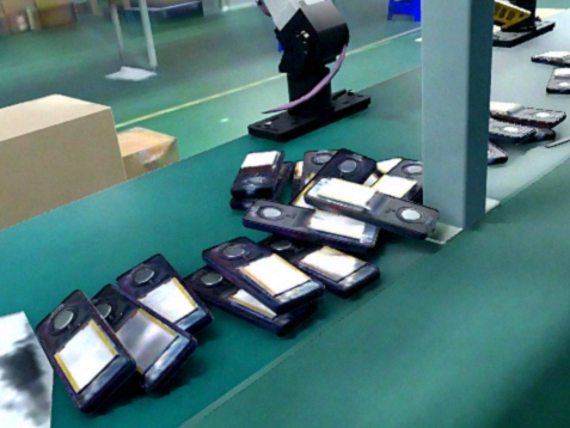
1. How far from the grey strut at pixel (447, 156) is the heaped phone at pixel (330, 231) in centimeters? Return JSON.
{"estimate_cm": 12.3}
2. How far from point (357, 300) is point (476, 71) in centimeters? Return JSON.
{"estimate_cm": 21.1}
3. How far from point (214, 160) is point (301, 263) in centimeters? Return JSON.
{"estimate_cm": 32.7}
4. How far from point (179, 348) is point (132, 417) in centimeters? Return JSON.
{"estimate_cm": 5.3}
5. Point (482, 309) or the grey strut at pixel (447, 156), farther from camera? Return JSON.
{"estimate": "grey strut at pixel (447, 156)"}
